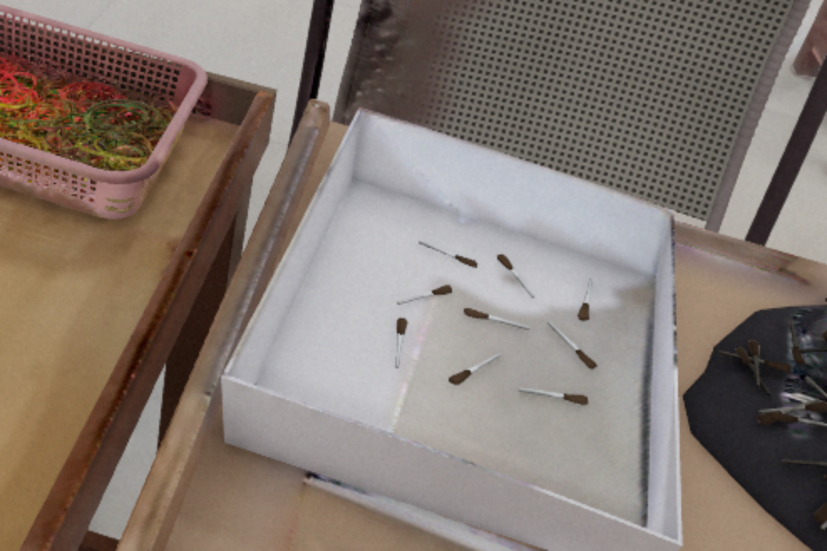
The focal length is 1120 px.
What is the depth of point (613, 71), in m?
1.126
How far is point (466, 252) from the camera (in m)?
0.803
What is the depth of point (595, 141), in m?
1.153
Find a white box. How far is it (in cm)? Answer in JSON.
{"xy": [362, 240], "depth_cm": 79.7}
